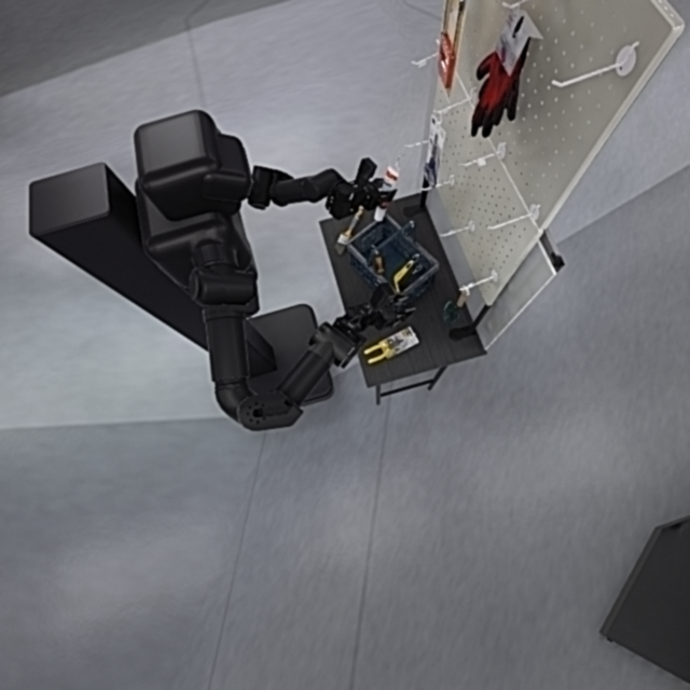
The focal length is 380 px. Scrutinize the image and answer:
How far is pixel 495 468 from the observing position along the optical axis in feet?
6.817

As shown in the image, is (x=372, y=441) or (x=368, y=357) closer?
(x=368, y=357)

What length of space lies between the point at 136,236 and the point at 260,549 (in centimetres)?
179.3

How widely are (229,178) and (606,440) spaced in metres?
2.279

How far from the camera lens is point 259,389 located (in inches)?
82.89

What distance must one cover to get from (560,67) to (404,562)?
209.2cm

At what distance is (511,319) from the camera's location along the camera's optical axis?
3.678 feet

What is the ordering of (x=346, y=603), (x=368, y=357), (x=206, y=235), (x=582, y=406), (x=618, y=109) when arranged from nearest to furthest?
(x=618, y=109), (x=206, y=235), (x=368, y=357), (x=346, y=603), (x=582, y=406)

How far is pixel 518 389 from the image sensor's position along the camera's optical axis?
2193mm

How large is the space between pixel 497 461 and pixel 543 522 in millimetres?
362

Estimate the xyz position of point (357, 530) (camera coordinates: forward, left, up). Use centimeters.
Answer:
(204.2, -6.7, -100.3)

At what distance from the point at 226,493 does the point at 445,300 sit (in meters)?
1.622

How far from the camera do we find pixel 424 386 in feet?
7.364

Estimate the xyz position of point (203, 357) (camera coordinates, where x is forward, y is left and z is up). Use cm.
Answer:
(241.8, 90.5, -7.9)

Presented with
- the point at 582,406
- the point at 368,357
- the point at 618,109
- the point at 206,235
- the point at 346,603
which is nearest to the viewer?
the point at 618,109

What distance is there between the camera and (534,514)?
199.4cm

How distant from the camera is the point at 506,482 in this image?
2.052m

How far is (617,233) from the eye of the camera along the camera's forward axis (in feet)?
7.987

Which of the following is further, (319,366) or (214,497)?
(214,497)

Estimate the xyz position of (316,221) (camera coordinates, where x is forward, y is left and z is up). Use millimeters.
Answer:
(2652, 200, 865)

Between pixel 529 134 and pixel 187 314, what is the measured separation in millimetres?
1086

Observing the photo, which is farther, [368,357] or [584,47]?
[368,357]

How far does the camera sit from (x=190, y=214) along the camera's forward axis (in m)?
0.865
